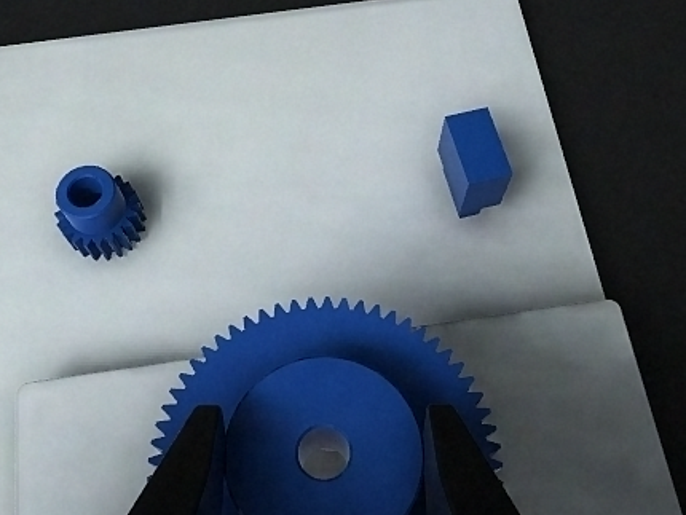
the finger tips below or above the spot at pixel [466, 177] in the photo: Below.
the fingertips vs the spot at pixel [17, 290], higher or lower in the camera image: Lower.
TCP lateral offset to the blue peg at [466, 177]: 4cm right.
